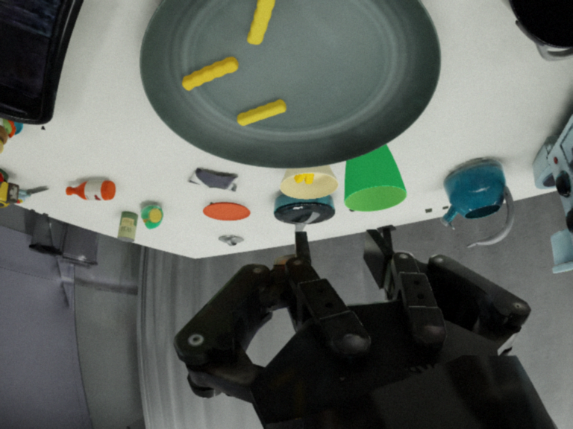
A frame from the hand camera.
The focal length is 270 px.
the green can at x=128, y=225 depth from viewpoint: 53.2 cm
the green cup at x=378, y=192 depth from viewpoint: 34.7 cm
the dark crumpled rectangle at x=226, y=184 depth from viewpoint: 42.6 cm
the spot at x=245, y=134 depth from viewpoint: 29.6 cm
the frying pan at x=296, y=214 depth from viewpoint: 47.8 cm
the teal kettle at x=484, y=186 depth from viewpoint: 34.4 cm
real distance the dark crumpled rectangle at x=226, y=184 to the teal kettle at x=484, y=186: 41.7 cm
